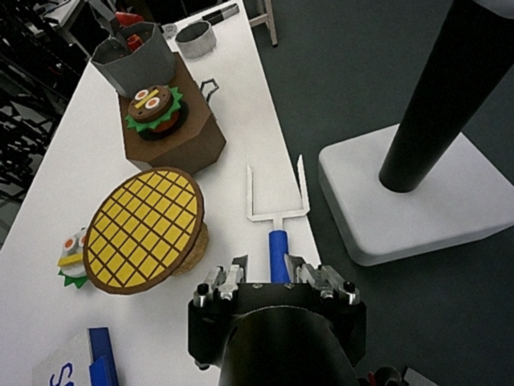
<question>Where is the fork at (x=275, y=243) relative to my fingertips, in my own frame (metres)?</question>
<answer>0.015 m right, 0.002 m up, 0.047 m forward</answer>
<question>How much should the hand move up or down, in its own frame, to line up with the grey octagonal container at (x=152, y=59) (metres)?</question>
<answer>0.310 m up</answer>
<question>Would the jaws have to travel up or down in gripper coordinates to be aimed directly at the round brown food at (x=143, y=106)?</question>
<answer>up</answer>
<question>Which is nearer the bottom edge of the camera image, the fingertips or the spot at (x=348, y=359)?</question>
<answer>the spot at (x=348, y=359)</answer>
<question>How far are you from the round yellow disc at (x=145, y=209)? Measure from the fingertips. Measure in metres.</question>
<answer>~0.161 m</answer>
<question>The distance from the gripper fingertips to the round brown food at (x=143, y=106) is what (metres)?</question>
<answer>~0.301 m</answer>
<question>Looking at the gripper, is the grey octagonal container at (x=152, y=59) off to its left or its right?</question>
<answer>left</answer>
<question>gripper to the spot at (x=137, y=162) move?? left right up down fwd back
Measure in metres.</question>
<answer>0.205 m left, 0.115 m up, 0.129 m forward</answer>
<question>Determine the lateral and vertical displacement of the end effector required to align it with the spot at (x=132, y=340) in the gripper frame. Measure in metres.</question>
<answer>0.176 m left, 0.130 m down</answer>
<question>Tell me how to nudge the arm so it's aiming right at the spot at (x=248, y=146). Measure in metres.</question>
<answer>0.024 m left, 0.150 m up</answer>
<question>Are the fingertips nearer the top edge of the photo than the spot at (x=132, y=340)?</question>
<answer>yes</answer>
